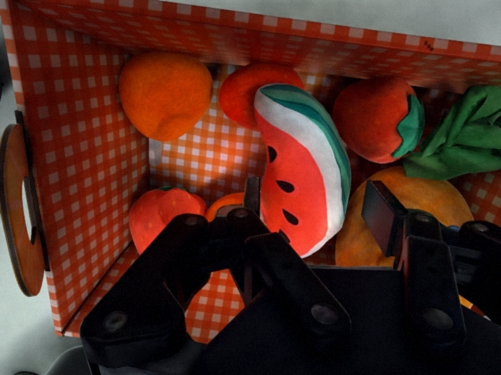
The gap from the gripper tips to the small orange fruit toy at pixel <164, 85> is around 10 cm.
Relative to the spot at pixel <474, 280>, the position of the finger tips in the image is higher.
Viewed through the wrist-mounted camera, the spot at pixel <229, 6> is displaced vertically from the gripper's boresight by 9 cm up.
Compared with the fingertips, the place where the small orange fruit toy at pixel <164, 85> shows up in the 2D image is higher.
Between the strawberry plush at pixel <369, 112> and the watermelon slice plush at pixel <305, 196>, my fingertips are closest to the watermelon slice plush.
